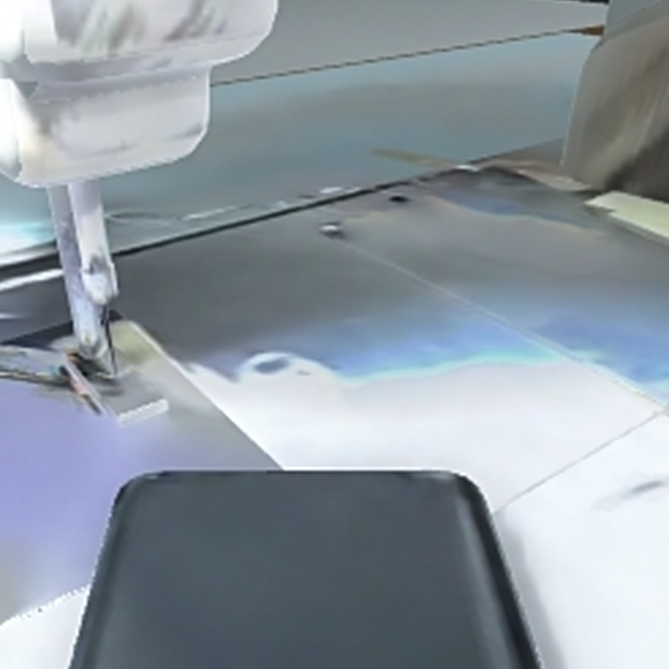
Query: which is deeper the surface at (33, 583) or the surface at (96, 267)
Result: Given the surface at (33, 583) and the surface at (96, 267), the farther one from the lens is the surface at (96, 267).
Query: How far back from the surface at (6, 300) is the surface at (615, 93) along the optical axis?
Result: Compared with the surface at (6, 300), the surface at (615, 93) is farther from the lens by 3.2 inches.
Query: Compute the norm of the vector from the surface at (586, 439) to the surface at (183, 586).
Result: The straight-line distance between the surface at (586, 439) and the surface at (183, 586) is 4.2 inches.
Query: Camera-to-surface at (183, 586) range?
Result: Measured from the camera, the surface at (183, 586) is 4.9 inches away.
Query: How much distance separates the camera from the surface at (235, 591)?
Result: The surface at (235, 591) is at a depth of 4.9 inches.
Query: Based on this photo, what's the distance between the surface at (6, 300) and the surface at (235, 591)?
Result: The distance separating the surface at (6, 300) and the surface at (235, 591) is roughly 6.2 inches.
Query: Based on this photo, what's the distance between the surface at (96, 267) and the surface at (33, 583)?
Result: The real-world distance between the surface at (96, 267) and the surface at (33, 583) is approximately 2.9 inches.
